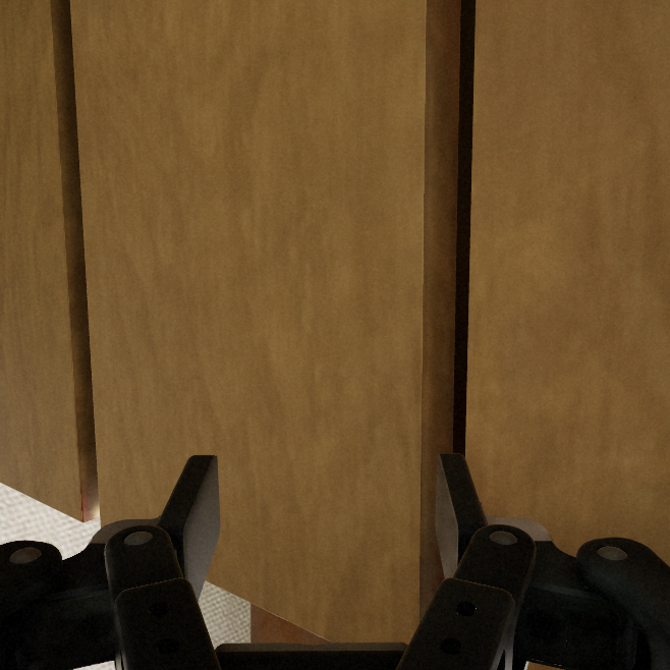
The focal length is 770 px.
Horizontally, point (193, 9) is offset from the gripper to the left.
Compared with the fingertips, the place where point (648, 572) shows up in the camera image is lower.
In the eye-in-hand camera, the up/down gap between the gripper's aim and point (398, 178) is 0.072 m up.
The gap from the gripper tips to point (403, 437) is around 0.051 m.
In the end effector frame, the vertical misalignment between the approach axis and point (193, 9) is 0.128 m up.
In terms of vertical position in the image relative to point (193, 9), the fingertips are further down.
